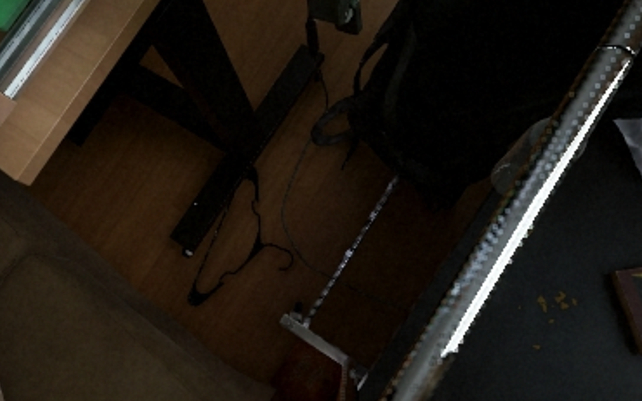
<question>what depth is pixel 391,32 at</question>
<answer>Approximately 99.6 cm.</answer>
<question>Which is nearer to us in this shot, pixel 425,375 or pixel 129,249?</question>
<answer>Pixel 425,375 is the nearer one.</answer>
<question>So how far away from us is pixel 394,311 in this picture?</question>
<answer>The depth is 110.7 cm.</answer>
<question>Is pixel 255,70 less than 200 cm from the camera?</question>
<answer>Yes</answer>
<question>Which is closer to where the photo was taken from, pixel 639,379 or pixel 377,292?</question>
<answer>Pixel 639,379 sits closer.</answer>
